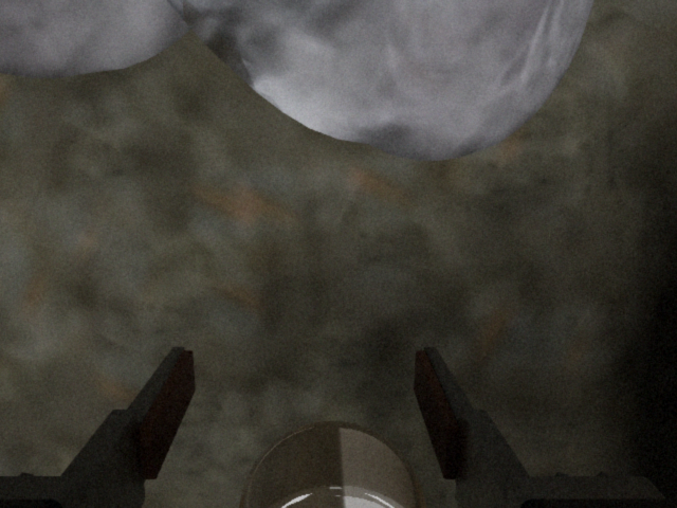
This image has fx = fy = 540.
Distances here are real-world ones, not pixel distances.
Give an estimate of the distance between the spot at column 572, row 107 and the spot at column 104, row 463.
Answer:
Approx. 253 millimetres
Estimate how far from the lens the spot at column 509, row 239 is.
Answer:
Approx. 271 millimetres
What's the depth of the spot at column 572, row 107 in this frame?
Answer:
Approx. 266 millimetres
